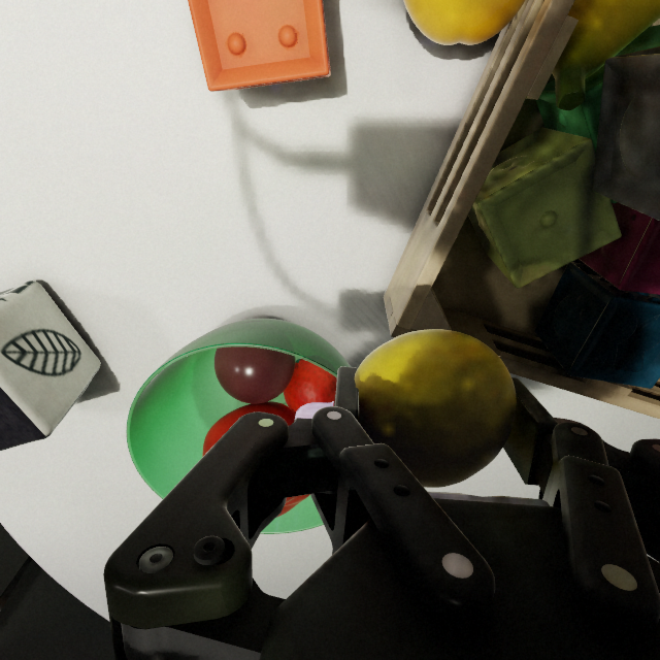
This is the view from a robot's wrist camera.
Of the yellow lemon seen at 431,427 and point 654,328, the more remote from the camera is point 654,328.
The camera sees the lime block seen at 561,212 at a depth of 8.4 in.
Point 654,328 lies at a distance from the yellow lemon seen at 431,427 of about 7.4 in.
